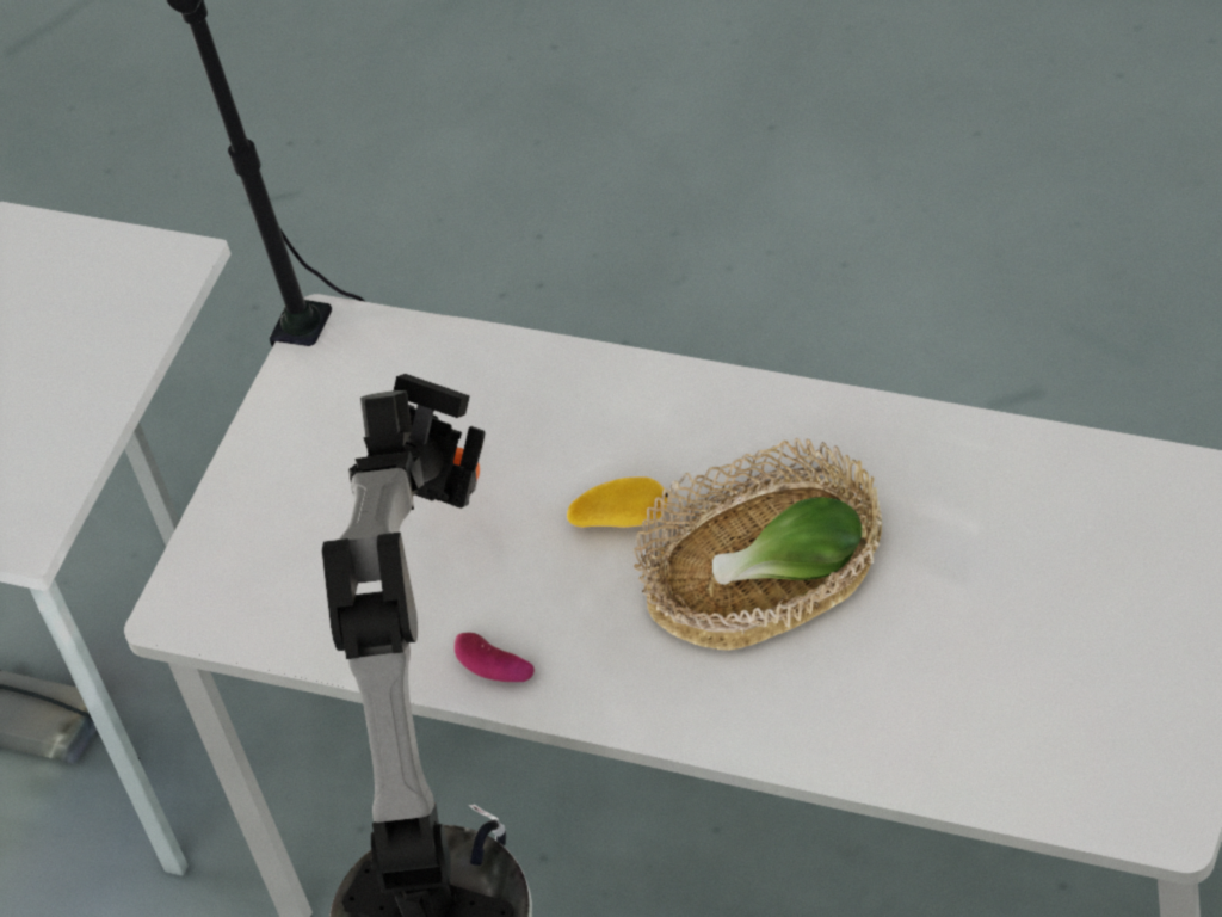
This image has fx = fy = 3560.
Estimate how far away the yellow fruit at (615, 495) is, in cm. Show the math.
Physical size ≈ 6.0 cm
Edge pixels: (615, 479), (615, 526)
Size in pixels = 526 − 479 = 47 px
Depth = focal length × physical size / size in pixels = 3560 × 6.0 / 47 = 454.5 cm
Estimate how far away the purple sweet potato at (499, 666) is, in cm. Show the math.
Physical size ≈ 10.1 cm
Edge pixels: (454, 642), (526, 680)
Size in pixels = √((526 − 454)² + (680 − 642)²) = 81 px
Depth = focal length × physical size / size in pixels = 3560 × 10.1 / 81 = 443.9 cm
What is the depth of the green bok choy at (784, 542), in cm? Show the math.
Physical size ≈ 8.6 cm
Edge pixels: (770, 521), (809, 580)
Size in pixels = √((809 − 770)² + (580 − 521)²) = 71 px
Depth = focal length × physical size / size in pixels = 3560 × 8.6 / 71 = 431.2 cm
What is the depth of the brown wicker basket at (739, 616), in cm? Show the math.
Physical size ≈ 30.5 cm
Edge pixels: (644, 583), (879, 505)
Size in pixels = √((879 − 644)² + (583 − 505)²) = 248 px
Depth = focal length × physical size / size in pixels = 3560 × 30.5 / 248 = 437.8 cm
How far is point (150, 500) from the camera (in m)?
5.463
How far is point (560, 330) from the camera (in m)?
5.716
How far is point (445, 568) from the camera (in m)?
4.480
